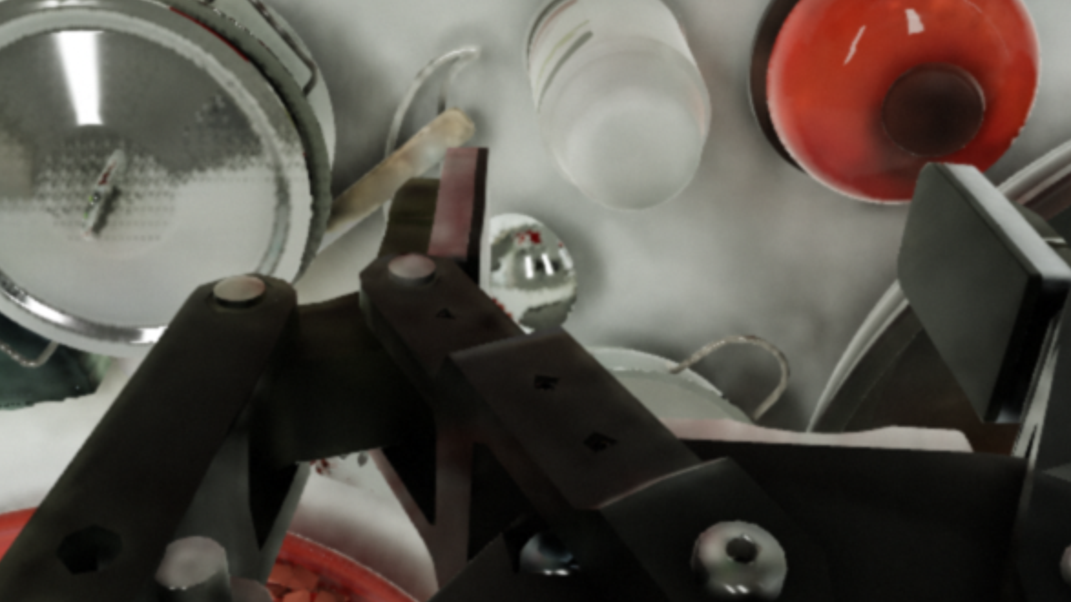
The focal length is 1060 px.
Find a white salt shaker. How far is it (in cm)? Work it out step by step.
Pixel: (652, 97)
Edges: (537, 118), (696, 65)
Apparent size = √((696 − 537)² + (118 − 65)²) = 168 px
True size ≈ 3.7 cm
Depth = focal length × true size / apparent size = 1060 × 3.7 / 168 = 23.3 cm
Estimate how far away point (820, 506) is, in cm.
9.2
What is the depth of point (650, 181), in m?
0.227
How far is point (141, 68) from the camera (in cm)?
24.5
